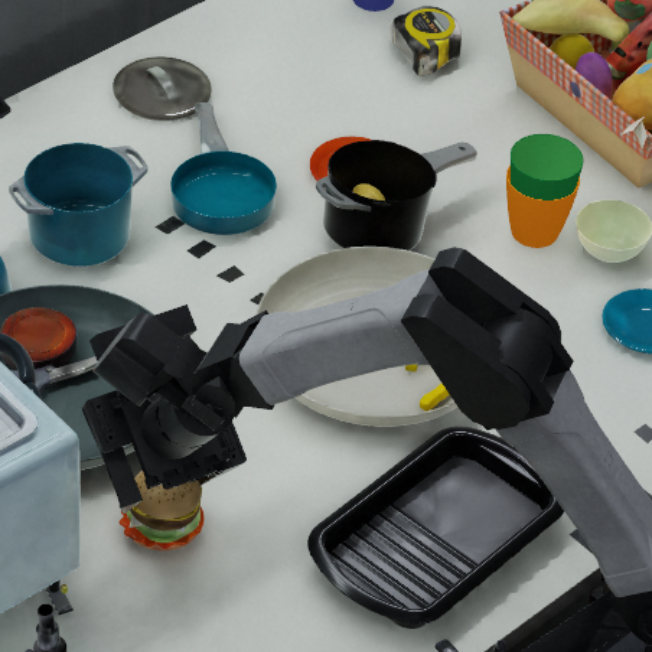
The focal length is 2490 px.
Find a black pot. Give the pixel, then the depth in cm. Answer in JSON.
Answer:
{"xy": [358, 227], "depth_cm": 260.1}

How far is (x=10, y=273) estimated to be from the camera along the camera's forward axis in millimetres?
2598

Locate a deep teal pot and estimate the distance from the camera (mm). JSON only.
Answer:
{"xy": [87, 202], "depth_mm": 2680}

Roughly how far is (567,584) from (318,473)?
10.56 inches

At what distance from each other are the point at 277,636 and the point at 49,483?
0.265m

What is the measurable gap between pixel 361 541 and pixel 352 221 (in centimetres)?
40.1

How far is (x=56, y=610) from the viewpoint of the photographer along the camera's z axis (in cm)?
227.0

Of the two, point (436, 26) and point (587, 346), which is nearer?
point (587, 346)

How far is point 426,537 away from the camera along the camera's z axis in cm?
235.9

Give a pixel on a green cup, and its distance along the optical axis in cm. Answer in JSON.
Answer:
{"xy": [551, 179], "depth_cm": 267.2}

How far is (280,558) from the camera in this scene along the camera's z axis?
7.653 feet

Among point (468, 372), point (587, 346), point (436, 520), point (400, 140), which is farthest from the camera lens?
point (400, 140)

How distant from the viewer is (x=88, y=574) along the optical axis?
230.6 centimetres

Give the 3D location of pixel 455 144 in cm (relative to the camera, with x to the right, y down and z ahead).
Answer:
(14.0, -19.6, 269.3)

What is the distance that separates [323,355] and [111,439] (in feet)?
0.957

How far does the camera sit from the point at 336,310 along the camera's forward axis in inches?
79.71

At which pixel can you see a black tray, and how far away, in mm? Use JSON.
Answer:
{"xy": [470, 486], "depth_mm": 2409}

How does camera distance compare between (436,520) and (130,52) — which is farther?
(130,52)

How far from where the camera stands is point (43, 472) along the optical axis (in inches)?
84.50

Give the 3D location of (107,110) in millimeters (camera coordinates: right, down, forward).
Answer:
(-246, -242, 2802)

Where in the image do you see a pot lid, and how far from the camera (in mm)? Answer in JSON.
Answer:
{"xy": [169, 98], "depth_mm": 2804}

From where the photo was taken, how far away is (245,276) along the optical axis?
2615 millimetres
